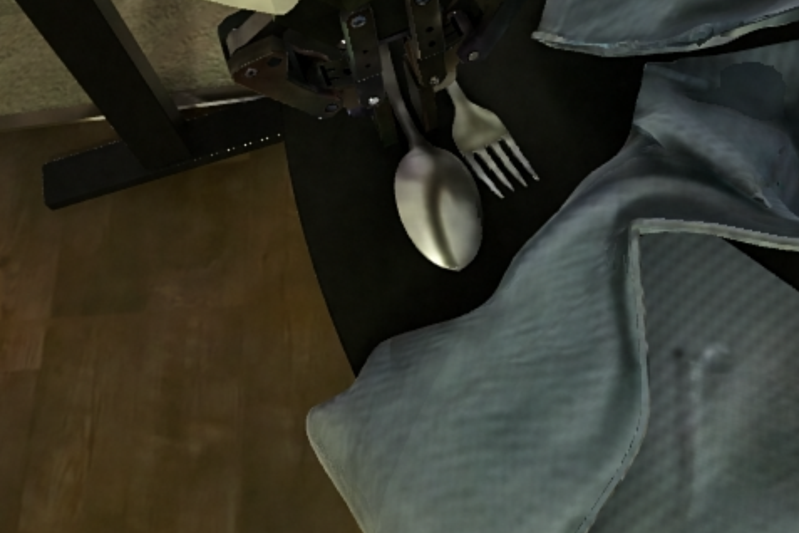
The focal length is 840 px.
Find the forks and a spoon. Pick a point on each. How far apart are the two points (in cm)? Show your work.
Forks: pixel (471, 134), depth: about 40.1 cm
Spoon: pixel (422, 203), depth: about 37.2 cm
Difference in the image plane: about 4.3 cm
Depth difference = 40.1 - 37.2 = 2.9 cm
Total distance = sqrt(difference in the image plane^2 + depth difference^2) = sqrt(4.3^2 + 2.9^2) = 5.2 cm
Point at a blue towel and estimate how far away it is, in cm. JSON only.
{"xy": [682, 517], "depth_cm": 31.0}
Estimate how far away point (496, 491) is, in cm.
29.9
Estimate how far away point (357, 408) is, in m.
0.34
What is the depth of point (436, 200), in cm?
37.2
